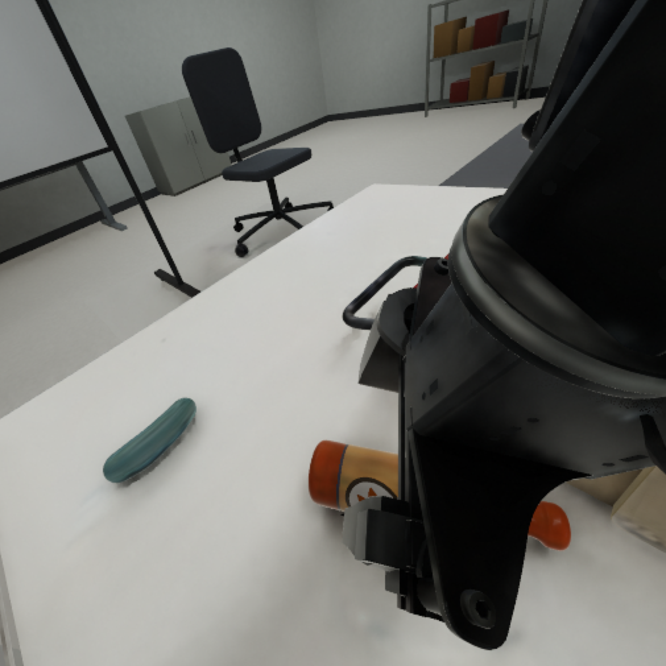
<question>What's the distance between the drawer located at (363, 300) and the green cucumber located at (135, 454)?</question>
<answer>0.192 m</answer>
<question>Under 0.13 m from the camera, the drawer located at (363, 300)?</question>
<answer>nope</answer>
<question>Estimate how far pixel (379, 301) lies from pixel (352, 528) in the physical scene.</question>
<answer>0.237 m</answer>
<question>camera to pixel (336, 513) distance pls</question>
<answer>0.187 m</answer>
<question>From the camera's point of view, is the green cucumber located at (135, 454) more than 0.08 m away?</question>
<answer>yep</answer>
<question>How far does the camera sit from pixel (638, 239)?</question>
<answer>0.043 m</answer>
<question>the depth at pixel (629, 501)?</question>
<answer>0.164 m</answer>
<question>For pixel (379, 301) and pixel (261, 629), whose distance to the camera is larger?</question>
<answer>pixel (379, 301)</answer>
